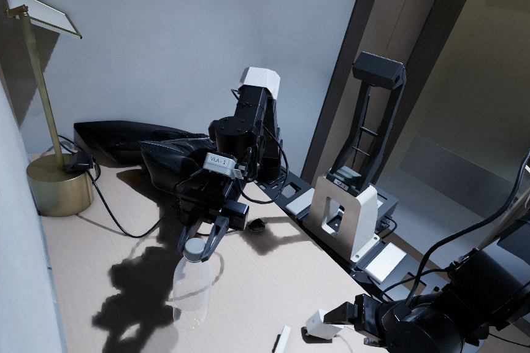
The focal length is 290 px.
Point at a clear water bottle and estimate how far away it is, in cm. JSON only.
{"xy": [189, 315], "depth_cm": 44.3}
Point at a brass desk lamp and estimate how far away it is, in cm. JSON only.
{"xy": [56, 184], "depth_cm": 61.8}
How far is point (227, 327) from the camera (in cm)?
53.4
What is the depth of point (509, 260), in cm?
29.1
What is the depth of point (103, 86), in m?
0.856
